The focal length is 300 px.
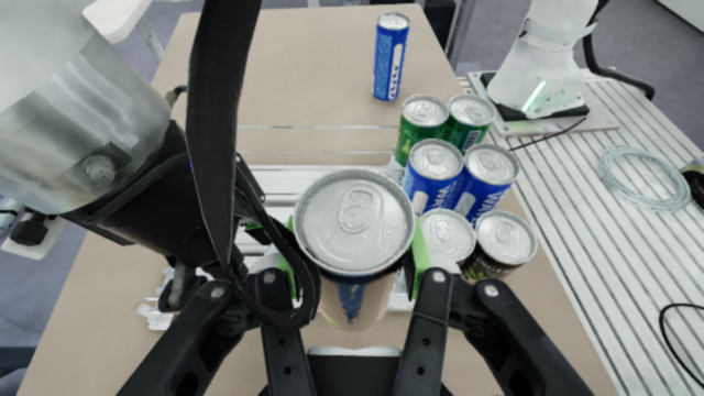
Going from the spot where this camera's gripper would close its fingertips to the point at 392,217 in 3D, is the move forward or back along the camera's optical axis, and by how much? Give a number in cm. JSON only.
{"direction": "back", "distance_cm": 3.4}

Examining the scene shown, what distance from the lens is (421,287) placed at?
0.373 ft

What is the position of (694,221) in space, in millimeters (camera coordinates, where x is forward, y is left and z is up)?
(577, -652, -45)

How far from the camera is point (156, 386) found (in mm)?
86

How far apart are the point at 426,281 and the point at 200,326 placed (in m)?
0.081

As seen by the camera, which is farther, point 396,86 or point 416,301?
point 396,86

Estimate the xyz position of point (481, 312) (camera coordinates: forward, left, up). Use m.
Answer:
(0.112, -0.048, -0.042)

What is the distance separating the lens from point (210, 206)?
0.102m

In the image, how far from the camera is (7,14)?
0.109 meters

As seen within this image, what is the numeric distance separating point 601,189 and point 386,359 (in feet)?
2.376

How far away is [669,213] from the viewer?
1.918ft

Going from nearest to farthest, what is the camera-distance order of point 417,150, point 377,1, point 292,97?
point 417,150 → point 292,97 → point 377,1

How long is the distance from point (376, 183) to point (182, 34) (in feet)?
2.529

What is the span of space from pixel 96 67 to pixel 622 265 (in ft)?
2.371

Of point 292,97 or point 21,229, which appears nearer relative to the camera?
point 21,229

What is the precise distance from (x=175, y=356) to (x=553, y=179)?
2.376ft

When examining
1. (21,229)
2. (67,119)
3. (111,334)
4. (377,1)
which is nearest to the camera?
(67,119)

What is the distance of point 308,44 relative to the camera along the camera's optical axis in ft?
2.201

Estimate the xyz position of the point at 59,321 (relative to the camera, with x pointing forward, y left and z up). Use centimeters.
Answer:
(34.2, 32.9, -14.0)

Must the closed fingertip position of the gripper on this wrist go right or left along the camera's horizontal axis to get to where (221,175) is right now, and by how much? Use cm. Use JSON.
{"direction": "left", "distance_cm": 4.8}

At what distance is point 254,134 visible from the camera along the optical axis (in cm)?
51.1

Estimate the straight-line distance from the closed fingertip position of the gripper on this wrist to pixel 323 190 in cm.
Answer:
3.4

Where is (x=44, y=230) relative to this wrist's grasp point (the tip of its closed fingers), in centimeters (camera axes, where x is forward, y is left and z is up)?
(3.8, 20.7, -0.8)

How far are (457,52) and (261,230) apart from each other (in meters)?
1.912

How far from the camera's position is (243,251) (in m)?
0.383

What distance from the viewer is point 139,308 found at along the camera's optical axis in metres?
0.308

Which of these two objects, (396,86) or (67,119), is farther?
(396,86)
